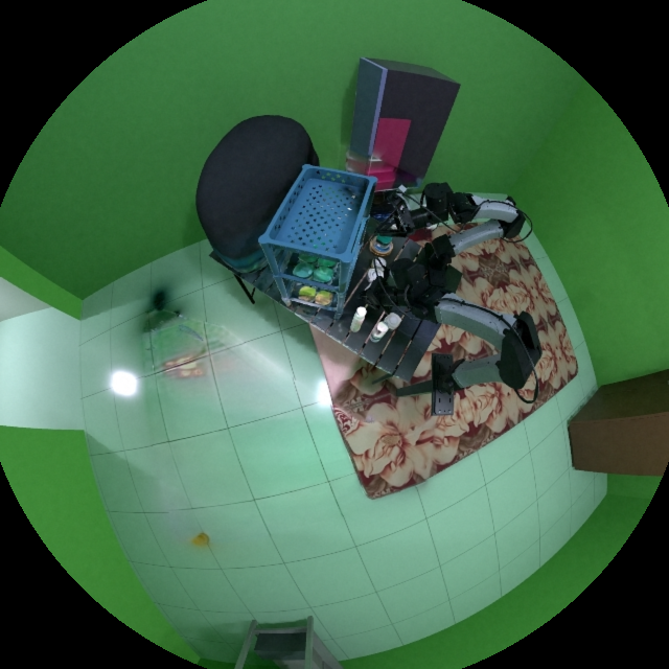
* **the blue plastic rack at (298,243) z distance from camera:** 51.5 cm
* **deeper of pixel (306,84) and pixel (220,574):** pixel (220,574)
* **depth of pixel (107,323):** 128.8 cm
* **pixel (186,240) depth value:** 142.5 cm
